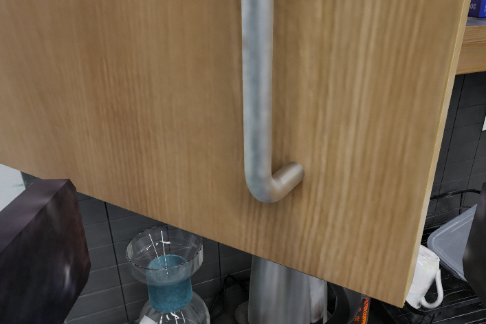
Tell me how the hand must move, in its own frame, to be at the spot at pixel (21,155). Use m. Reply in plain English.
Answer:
Go 0.164 m to the left, 0.067 m down and 0.188 m forward.
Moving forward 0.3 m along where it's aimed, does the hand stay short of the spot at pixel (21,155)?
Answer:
no
